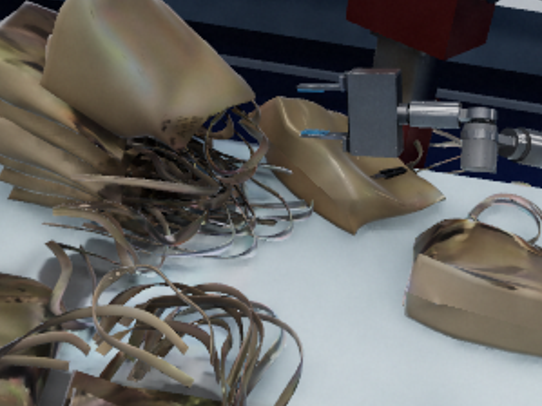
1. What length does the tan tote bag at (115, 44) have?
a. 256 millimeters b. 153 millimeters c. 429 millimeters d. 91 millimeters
c
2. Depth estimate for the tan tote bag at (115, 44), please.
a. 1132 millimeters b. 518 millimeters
a
